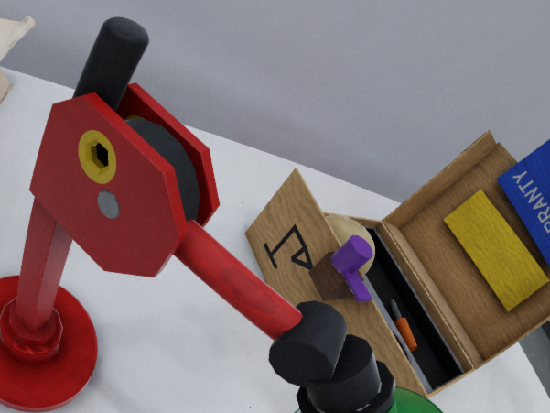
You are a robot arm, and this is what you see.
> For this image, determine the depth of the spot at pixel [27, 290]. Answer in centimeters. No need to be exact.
Around 16cm.
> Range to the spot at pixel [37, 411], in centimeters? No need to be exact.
Looks like 18cm.
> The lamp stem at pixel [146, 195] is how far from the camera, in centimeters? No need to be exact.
The lamp stem at pixel [146, 195] sits about 11cm away.
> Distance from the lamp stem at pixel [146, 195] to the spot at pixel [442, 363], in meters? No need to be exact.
Roughly 0.41m in a straight line.
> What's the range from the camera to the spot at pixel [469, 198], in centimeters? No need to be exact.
About 47cm from the camera.
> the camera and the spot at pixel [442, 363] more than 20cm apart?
Yes
